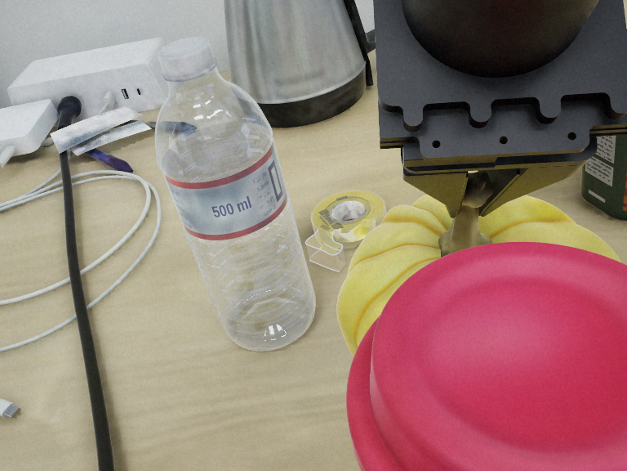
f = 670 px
Which of the white charging cable near (129, 174) and the black cord near (99, 413) is at the front, depth-wise? The black cord.
The yellow tape dispenser near (327, 218): more than 20 cm from the lens or not? Reply YES or NO. YES.
What depth does the camera see the clear plastic water bottle near (263, 302) at? 40 cm.
